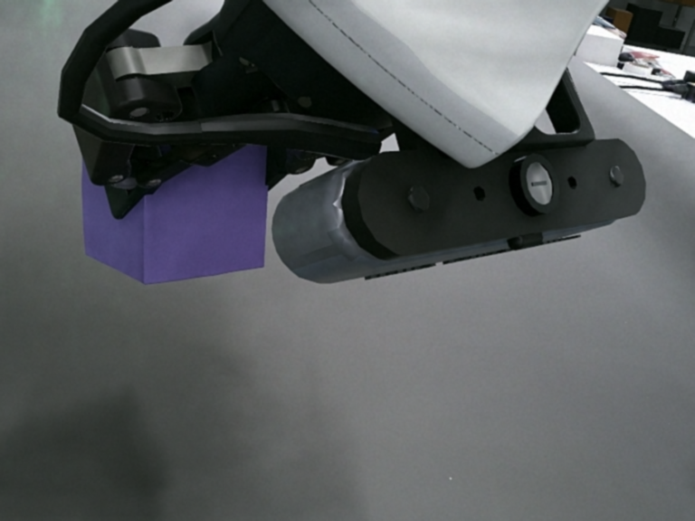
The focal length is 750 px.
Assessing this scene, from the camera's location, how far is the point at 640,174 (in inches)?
9.18

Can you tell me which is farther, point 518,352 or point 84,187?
point 518,352

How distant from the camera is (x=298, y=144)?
0.177 metres

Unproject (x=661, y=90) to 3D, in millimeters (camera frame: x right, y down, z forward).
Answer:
(594, -321, 1423)

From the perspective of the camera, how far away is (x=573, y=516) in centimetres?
35.1

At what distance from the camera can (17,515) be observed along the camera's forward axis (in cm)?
29.6

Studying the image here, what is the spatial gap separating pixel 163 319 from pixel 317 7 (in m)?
0.325

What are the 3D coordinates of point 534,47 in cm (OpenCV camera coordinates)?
(3.7, -4.3, 15.0)

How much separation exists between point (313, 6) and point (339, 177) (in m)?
0.041

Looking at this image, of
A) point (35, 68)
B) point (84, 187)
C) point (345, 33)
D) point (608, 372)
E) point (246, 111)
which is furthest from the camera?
point (35, 68)

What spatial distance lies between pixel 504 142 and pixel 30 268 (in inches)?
15.16

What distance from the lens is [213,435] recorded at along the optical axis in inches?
14.04

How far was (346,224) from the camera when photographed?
0.540 ft

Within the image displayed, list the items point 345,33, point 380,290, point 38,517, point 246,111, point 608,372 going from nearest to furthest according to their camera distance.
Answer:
point 345,33
point 246,111
point 38,517
point 608,372
point 380,290

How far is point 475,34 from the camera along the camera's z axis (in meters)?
0.143

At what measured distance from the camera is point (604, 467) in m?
0.388

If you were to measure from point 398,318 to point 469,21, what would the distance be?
13.89 inches

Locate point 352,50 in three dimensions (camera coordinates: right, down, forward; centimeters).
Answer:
(0.1, -4.0, 14.2)

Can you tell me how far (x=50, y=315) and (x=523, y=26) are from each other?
34.6 centimetres

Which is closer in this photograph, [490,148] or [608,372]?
[490,148]

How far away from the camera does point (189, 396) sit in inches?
14.92

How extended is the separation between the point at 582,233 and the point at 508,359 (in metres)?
0.259

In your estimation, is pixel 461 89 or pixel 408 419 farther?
pixel 408 419
